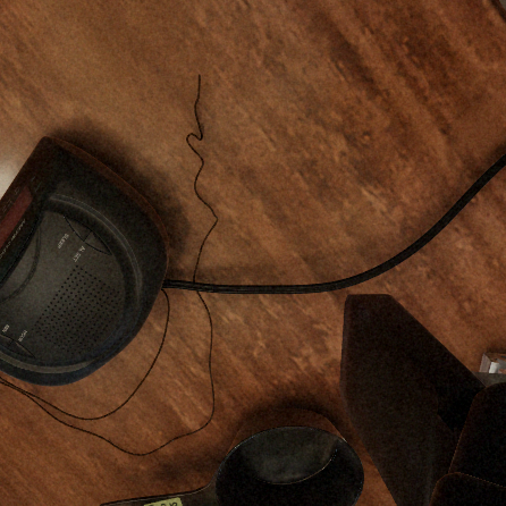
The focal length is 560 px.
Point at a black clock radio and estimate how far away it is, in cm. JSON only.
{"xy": [81, 305], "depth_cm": 30.6}
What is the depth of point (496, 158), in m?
0.33
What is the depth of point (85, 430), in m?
0.39
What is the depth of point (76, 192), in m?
0.29
